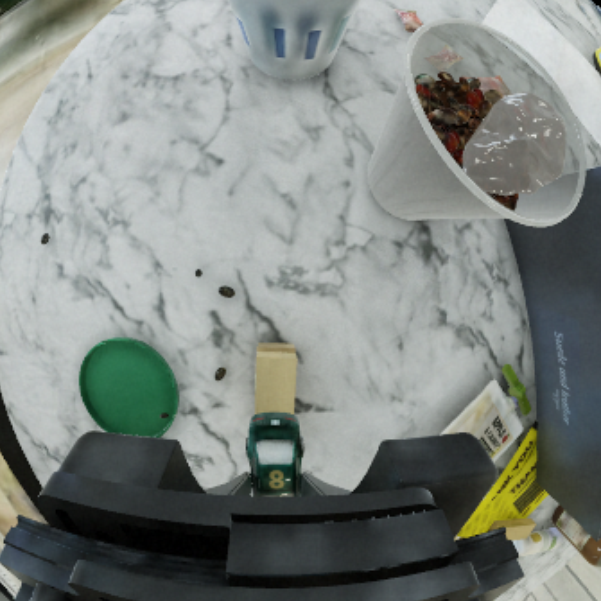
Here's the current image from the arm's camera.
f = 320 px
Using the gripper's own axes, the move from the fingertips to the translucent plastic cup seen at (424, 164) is 6.0 centimetres to the right, 14.7 centimetres up and 1.8 centimetres forward.
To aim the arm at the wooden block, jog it 0.1 centimetres to the left and 2.4 centimetres up.
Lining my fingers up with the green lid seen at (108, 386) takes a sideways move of 13.1 centimetres to the left.
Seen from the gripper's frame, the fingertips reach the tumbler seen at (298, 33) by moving 1.4 centimetres to the right, 23.3 centimetres up and 7.9 centimetres forward.
